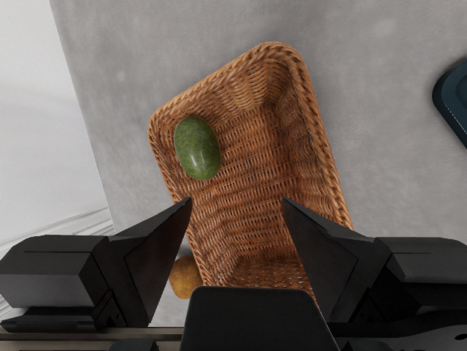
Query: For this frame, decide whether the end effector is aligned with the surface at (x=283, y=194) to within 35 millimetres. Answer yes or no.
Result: no
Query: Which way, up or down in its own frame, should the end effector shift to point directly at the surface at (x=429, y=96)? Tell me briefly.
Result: Move up.
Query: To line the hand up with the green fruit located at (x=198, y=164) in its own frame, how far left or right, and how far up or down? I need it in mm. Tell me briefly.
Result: It's 46 millimetres left and 12 millimetres up.
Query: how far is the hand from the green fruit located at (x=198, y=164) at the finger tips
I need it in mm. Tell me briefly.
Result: Looks like 81 millimetres.
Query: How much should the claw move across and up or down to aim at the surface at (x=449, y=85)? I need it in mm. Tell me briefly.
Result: Go 215 millimetres right and 97 millimetres up.
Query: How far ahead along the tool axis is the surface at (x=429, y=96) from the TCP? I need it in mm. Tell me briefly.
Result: Estimated 75 millimetres.
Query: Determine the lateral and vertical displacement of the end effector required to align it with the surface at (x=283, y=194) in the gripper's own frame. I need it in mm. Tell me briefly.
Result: It's 68 millimetres right and 35 millimetres down.
